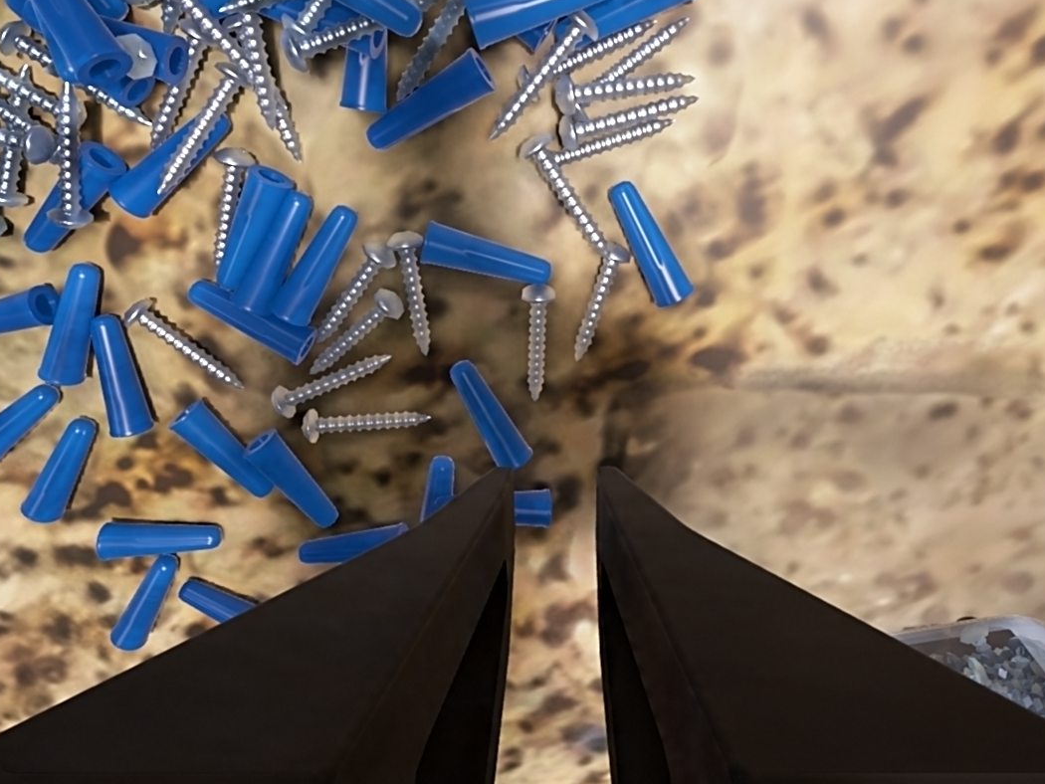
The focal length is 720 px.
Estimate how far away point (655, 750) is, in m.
0.08
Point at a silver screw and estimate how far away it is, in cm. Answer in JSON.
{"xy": [528, 294], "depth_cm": 15.8}
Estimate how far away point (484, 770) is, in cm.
8.1
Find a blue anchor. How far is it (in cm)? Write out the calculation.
Position in the image: (256, 224)
Edges: (217, 271), (275, 170)
Size in pixels = √((275 − 217)² + (271 − 170)²) = 116 px
True size ≈ 2.6 cm
Depth = focal length × true size / size in pixels = 720 × 2.6 / 116 = 16.1 cm
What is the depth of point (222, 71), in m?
0.14
